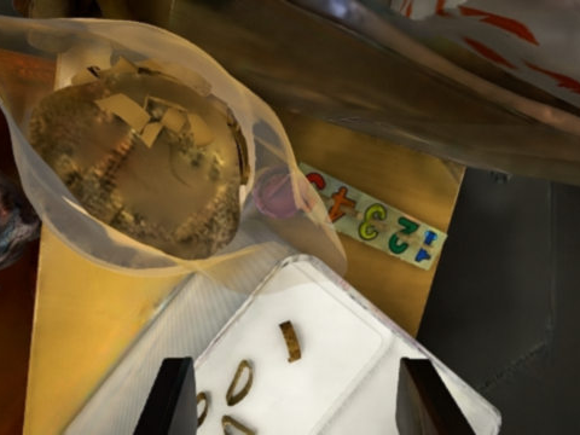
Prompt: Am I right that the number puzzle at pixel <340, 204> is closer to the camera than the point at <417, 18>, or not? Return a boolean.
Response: false

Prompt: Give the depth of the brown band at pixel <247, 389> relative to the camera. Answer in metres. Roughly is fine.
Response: 0.44 m

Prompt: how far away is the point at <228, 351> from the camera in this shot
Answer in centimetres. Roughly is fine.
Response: 43 cm

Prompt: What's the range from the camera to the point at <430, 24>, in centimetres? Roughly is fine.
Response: 27 cm

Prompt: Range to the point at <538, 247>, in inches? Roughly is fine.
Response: 18 in

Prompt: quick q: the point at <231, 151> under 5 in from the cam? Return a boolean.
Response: false

